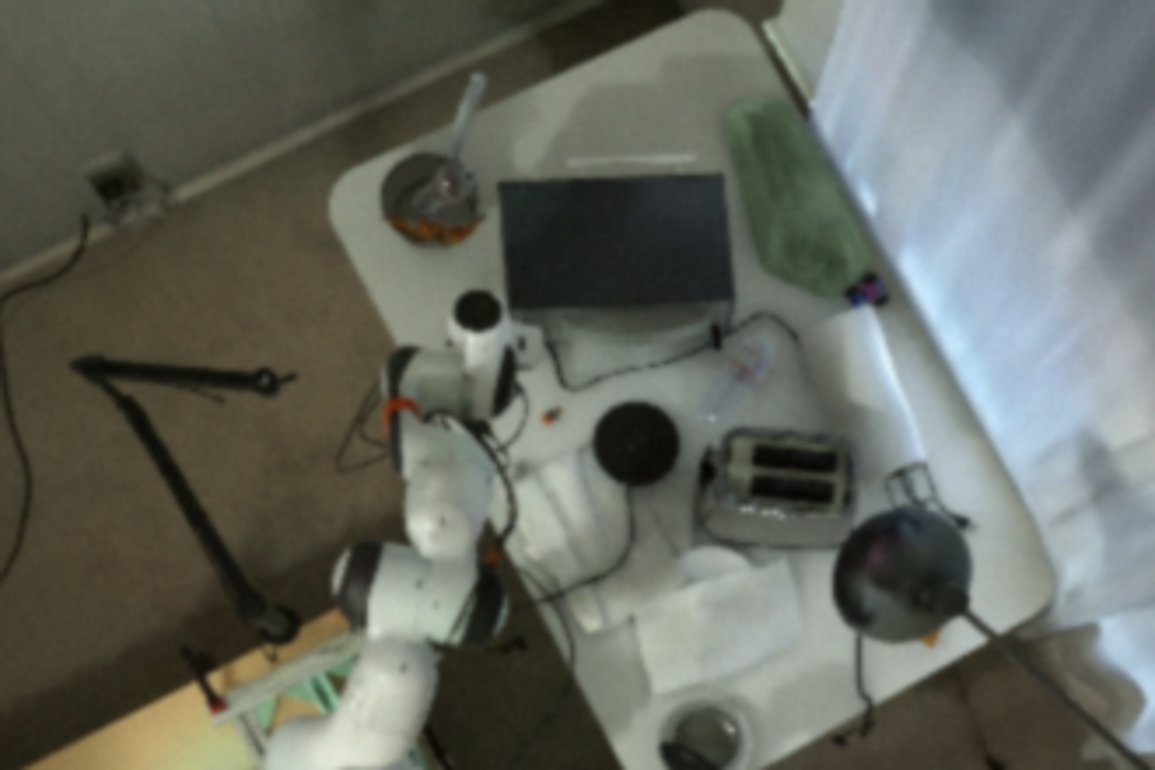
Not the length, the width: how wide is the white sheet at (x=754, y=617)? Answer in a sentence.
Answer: That'd be about 0.5 ft.
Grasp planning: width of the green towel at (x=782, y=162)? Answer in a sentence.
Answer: That'd be about 0.5 ft.
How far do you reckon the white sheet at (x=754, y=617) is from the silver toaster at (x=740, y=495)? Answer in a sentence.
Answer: I'd say 0.8 ft.
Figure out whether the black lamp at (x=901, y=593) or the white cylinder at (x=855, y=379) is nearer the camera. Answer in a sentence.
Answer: The black lamp is nearer.
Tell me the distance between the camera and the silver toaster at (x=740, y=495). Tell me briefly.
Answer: Depth: 9.0 ft.
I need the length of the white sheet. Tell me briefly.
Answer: Estimated 0.9 ft.
